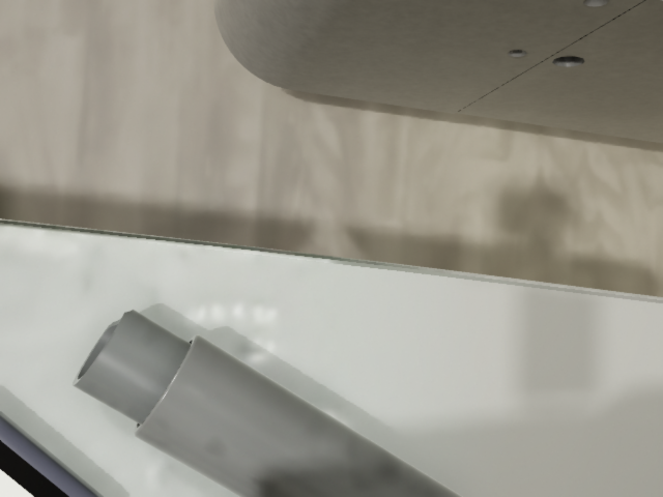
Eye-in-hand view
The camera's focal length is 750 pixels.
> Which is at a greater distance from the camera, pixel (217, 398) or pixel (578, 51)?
Pixel (578, 51).
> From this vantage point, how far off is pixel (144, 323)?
16.4 centimeters.
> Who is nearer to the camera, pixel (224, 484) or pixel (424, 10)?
Pixel (224, 484).
